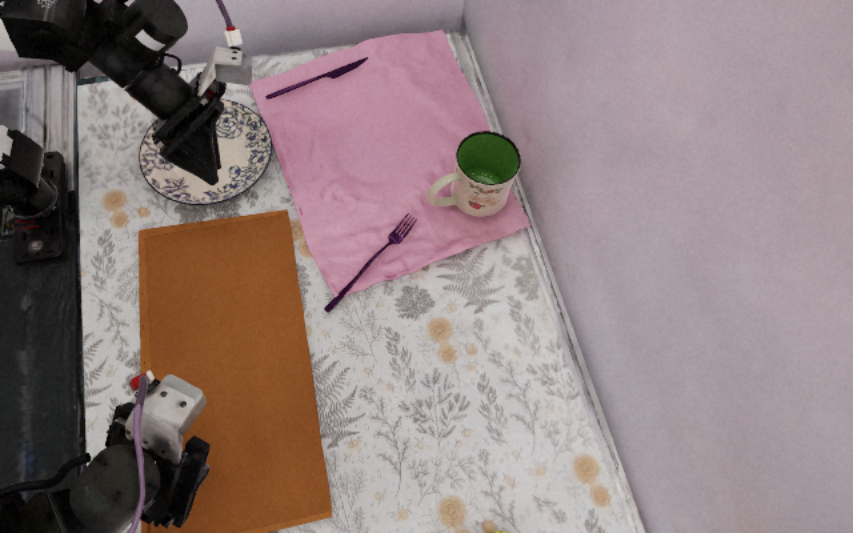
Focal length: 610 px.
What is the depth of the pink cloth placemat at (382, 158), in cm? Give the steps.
True size ≈ 37.9 cm
Edges: (290, 192), (486, 121)
Size in pixels = sqrt((486 - 290)^2 + (192 - 121)^2) = 208 px
Distance from the camera = focal length * true size / size in pixels = 610 * 37.9 / 208 = 111.1 cm
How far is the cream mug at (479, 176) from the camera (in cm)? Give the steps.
True size ≈ 13.8 cm
Edges: (459, 207), (506, 137)
Size in pixels = sqrt((506 - 459)^2 + (207 - 137)^2) = 84 px
Distance from the camera = focal length * true size / size in pixels = 610 * 13.8 / 84 = 100.2 cm
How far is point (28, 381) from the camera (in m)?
0.87
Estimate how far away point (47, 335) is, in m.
0.90
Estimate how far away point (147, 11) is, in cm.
64.8
